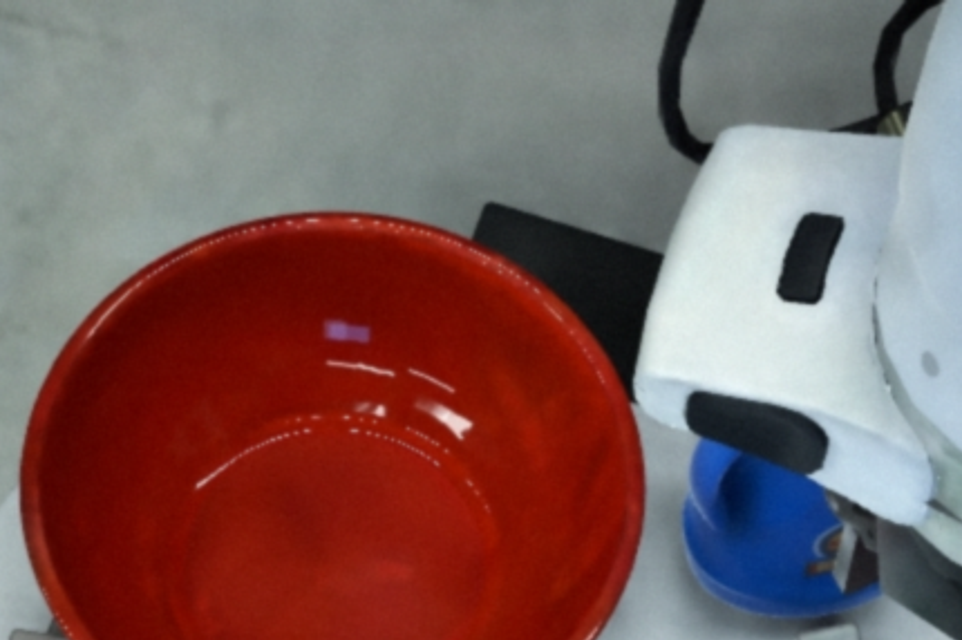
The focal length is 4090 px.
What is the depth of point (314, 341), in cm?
110.2
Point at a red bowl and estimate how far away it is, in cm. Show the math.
Location: (202, 493)
Opposite edges: (20, 490), (645, 490)
Apparent size = 645 − 20 = 625 px
True size ≈ 16.0 cm
Depth = focal length × true size / apparent size = 4090 × 16.0 / 625 = 104.7 cm
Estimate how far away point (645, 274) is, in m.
1.586
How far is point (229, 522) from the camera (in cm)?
109.5
